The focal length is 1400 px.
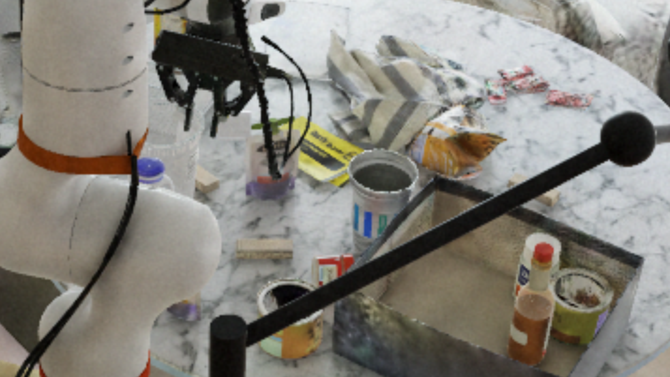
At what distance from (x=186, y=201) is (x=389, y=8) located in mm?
1187

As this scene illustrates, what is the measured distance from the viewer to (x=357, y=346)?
5.706ft

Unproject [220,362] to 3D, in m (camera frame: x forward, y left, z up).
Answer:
(1.057, 0.085, -0.131)

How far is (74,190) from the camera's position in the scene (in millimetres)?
1346

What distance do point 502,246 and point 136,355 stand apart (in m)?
0.631

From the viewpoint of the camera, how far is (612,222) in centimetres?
202.5

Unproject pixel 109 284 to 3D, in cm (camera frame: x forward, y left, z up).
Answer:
(135.0, 21.3, -9.1)

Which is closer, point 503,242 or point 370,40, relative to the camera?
point 503,242

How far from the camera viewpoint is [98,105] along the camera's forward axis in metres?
1.246

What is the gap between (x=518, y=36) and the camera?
243.1 cm

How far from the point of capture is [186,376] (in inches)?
68.33

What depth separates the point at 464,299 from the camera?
1865 millimetres

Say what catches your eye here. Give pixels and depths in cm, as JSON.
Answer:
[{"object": "cloth", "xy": [395, 113], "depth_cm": 209.6}, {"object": "sauce bottle", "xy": [528, 332], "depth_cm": 173.3}]

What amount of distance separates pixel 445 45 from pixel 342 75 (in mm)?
241

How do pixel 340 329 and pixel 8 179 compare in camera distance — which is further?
pixel 340 329

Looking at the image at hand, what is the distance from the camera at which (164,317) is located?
1.805 m

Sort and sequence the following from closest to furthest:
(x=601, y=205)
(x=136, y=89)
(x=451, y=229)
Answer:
(x=451, y=229) → (x=136, y=89) → (x=601, y=205)

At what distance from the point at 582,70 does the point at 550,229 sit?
0.593 meters
